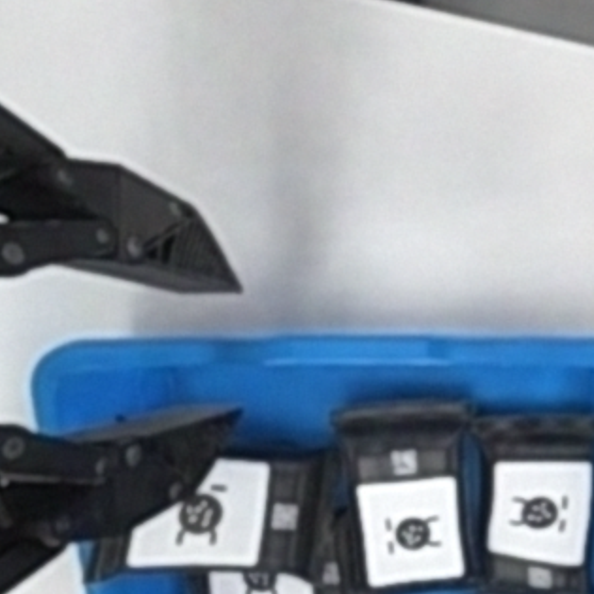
From where the picture was taken, the black packet at (538,510) is about 0.224 m away.
In camera coordinates, point (306,508) has a depth of 0.260 m.
In the real scene, point (306,508) and point (396,264) are separated by 0.154 m, point to point.
In this image, the depth of point (317,304) is roughly 0.289 m.
